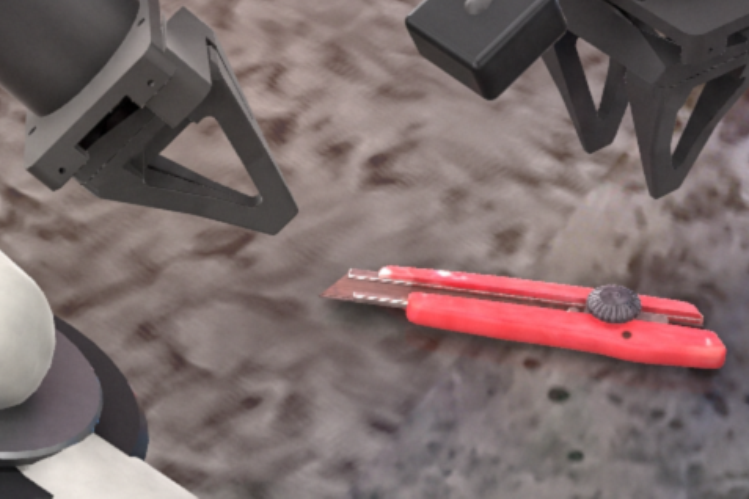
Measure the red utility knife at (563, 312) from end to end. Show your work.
True size ≈ 15.5 cm
Endpoints: (345, 275), (719, 339)
Apparent size = √((719 - 345)² + (339 - 275)²) = 379 px
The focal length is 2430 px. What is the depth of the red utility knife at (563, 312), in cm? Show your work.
Depth = focal length · true size / apparent size = 2430 · 15.5 / 379 = 99.4 cm
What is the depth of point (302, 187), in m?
1.063
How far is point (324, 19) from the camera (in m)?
1.177
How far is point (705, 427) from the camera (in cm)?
95.3
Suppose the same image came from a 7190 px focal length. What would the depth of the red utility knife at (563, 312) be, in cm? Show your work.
Depth = focal length · true size / apparent size = 7190 · 15.5 / 379 = 294.1 cm
